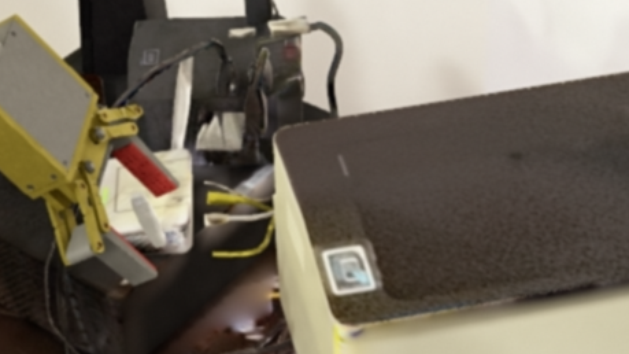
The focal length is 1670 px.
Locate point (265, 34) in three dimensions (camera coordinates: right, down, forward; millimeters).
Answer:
(-50, -143, 1686)

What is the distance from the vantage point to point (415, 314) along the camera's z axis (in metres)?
1.23

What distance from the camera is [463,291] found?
1.25m

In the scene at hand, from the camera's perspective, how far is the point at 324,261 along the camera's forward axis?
4.135 feet

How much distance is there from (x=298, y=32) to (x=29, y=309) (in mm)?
371

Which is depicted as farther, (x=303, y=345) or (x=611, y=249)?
(x=303, y=345)

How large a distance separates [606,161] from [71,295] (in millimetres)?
517

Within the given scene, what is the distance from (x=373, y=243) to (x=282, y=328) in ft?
1.16

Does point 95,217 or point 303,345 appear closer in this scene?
point 95,217

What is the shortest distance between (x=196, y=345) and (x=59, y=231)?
0.41 meters

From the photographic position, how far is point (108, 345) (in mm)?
1549

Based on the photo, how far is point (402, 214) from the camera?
4.237 ft

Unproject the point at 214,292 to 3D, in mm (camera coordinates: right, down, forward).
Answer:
(-98, 113, 1636)

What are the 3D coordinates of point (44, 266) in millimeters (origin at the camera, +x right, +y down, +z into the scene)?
(-251, 83, 1547)

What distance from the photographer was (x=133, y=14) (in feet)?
5.68

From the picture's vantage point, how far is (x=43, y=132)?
1.18 meters

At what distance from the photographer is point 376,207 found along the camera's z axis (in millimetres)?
1295

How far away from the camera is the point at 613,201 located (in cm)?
130.5

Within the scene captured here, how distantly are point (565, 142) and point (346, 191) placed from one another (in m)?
0.19

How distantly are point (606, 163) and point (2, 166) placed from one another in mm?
476
